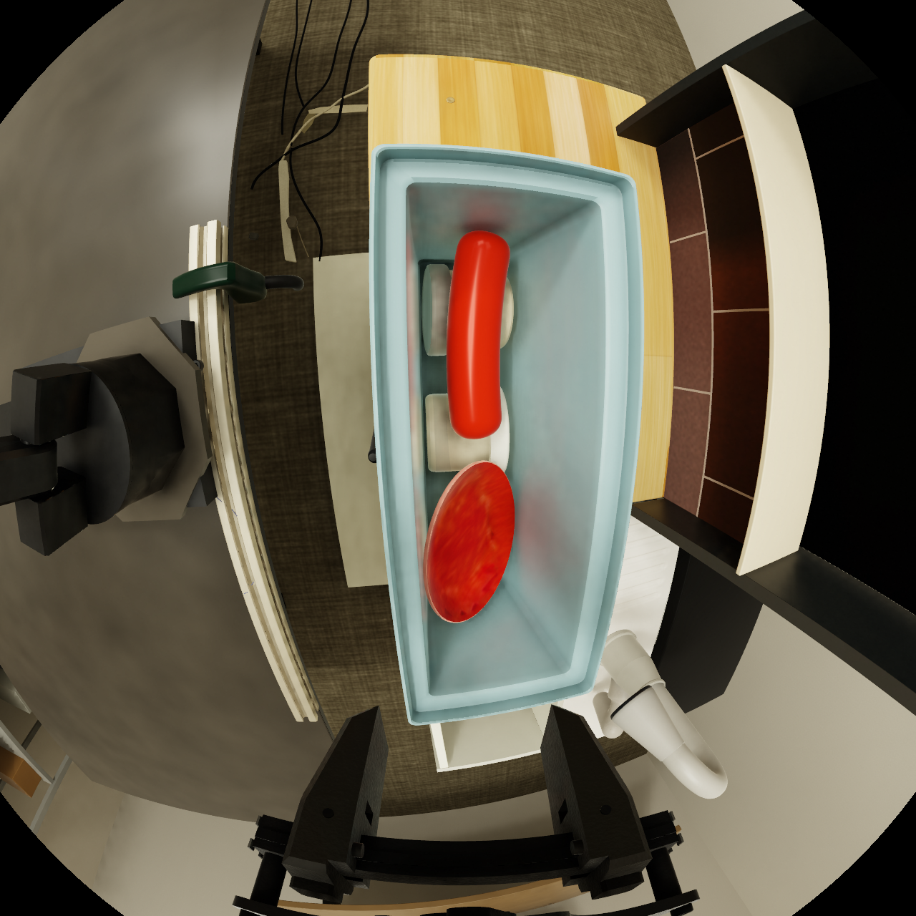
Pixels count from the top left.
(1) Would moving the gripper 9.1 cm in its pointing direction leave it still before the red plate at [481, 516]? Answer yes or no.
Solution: Yes
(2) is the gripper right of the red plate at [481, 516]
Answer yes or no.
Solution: No
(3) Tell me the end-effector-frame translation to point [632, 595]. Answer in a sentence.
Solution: The gripper should go 17.5 cm right, 12.0 cm down and 23.1 cm forward.
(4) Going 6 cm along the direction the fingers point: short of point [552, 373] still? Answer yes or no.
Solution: Yes
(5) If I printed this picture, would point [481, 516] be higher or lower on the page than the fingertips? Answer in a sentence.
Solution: Point [481, 516] is higher in the picture.
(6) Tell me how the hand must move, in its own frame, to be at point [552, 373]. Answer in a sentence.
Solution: In the end effector's frame, the offset from the fingertips to point [552, 373] is 4.6 cm right, 9.7 cm up and 12.3 cm forward.
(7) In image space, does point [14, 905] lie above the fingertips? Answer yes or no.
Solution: No.
